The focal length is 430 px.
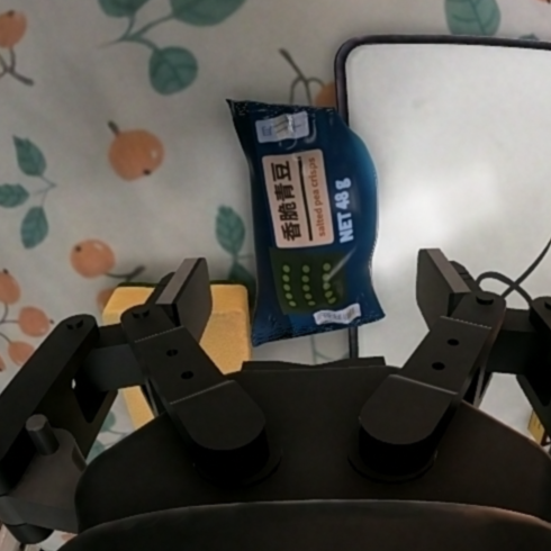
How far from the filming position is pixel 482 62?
174 millimetres

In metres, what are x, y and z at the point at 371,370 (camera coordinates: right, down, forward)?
(0.019, 0.020, 0.087)

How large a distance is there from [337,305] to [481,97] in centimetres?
12.3

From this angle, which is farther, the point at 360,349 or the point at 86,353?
the point at 360,349

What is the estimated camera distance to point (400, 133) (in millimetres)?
189

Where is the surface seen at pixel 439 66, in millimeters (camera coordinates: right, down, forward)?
(75, -97, 175)

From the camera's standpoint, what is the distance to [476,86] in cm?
17.9

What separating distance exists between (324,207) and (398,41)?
85 millimetres

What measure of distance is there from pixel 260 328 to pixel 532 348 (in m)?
0.14

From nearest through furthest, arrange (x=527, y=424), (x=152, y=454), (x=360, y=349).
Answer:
(x=152, y=454) → (x=360, y=349) → (x=527, y=424)

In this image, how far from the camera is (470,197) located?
203 mm

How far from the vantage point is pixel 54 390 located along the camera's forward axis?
0.284 ft

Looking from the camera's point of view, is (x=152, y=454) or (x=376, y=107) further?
(x=376, y=107)

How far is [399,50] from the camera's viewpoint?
0.565 feet

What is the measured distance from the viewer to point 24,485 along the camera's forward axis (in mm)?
68

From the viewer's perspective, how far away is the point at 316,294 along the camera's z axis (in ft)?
0.62

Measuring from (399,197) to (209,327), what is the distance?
0.359 feet
